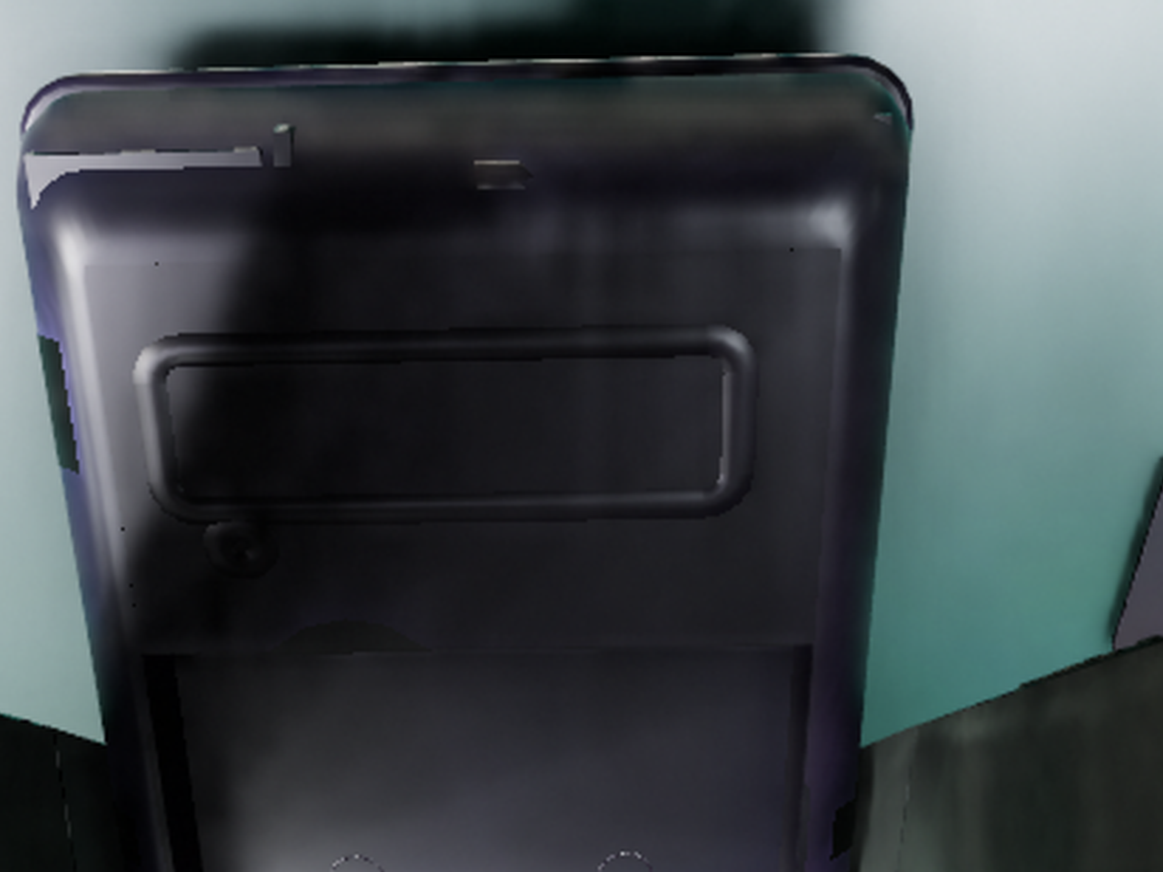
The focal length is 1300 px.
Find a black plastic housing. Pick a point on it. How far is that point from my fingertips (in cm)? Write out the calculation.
Where the fingertips would meet: at (488, 728), depth ~ 10.0 cm
Black plastic housing: at (523, 419), depth ~ 7.9 cm
Ahead = object depth - fingertip depth = 7.9 - 10.0 = -2.1 cm
Right of the fingertips ~ 0.3 cm
Down from the fingertips ~ -2.5 cm
Total distance = sqrt(ahead**2 + right**2 + down**2) = sqrt((-2.1)**2 + 0.3**2 + (-2.5)**2) = 3.3 cm
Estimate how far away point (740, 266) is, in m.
0.076
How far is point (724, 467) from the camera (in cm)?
8.0
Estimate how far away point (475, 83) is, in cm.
8.0
